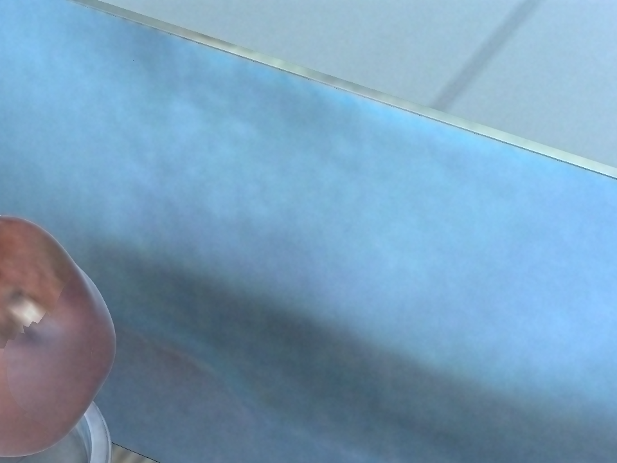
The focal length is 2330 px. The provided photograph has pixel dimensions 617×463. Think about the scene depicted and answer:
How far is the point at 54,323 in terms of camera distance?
0.472 m

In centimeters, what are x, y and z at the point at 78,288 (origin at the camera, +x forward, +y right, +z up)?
(48.0, -4.7, -1.2)

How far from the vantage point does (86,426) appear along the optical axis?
0.527 metres

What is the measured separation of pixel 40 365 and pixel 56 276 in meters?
0.020

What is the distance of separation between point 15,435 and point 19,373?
0.68 inches

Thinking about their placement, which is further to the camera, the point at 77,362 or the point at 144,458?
the point at 144,458

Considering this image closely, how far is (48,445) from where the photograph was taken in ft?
1.603

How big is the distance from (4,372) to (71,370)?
0.054 feet

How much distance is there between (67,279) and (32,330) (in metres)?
0.016

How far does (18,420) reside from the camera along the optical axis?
47.2 cm

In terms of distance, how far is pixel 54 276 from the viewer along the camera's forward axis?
477 millimetres

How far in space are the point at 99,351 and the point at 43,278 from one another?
20 millimetres

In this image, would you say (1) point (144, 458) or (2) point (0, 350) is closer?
(2) point (0, 350)

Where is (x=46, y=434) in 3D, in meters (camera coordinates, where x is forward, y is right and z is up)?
(0.483, -0.054, -0.042)

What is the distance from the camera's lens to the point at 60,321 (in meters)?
0.473

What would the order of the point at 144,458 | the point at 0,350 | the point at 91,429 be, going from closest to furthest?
the point at 0,350
the point at 91,429
the point at 144,458

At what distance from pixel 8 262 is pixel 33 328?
0.052 ft

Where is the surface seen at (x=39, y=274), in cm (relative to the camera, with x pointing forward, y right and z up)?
(47.6, -5.5, -0.9)

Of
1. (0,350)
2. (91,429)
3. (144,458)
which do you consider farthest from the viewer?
(144,458)

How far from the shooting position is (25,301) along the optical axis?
1.544 feet

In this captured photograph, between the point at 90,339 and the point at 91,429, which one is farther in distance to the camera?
the point at 91,429

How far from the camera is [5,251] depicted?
476 millimetres

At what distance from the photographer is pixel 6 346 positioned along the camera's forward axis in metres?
0.464
